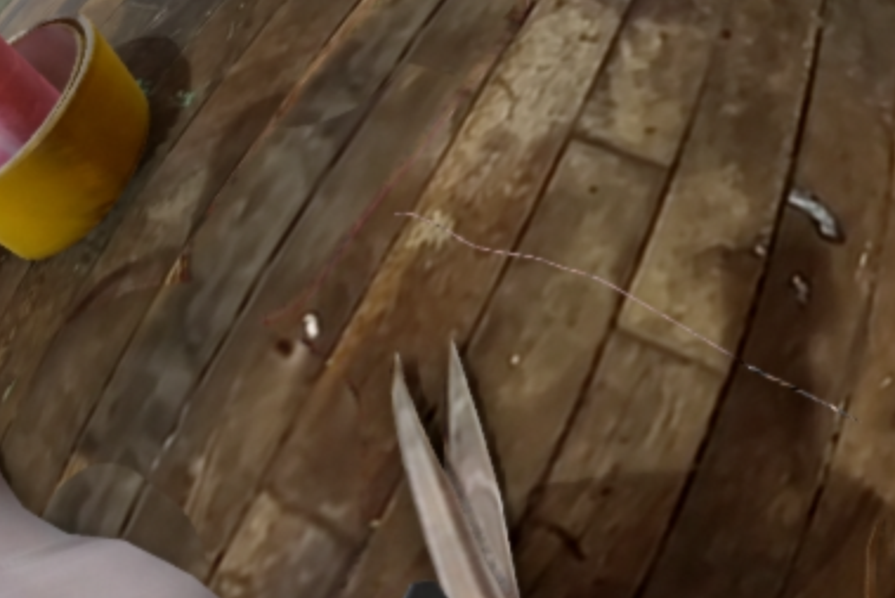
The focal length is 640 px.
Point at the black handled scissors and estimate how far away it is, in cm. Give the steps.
Location: (461, 549)
Opposite edges: (422, 535), (502, 512)
Apparent size = sqrt((502 - 422)^2 + (535 - 512)^2) = 83 px
Real size ≈ 2.1 cm
Distance = focal length * real size / apparent size = 640 * 2.1 / 83 = 16.2 cm
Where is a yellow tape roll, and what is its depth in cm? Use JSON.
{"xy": [88, 164], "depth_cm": 20.7}
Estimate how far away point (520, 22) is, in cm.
21.4
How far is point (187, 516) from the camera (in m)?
0.180
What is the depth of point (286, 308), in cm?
19.5
